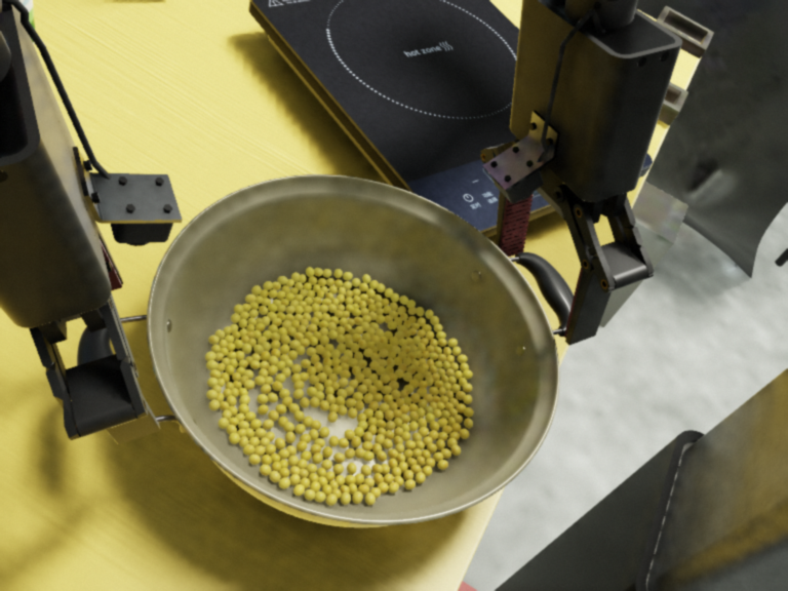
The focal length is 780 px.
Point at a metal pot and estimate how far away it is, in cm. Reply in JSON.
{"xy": [423, 262], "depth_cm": 61.1}
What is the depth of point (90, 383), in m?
0.340
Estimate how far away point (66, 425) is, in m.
0.329
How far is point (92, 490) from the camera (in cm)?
46.9
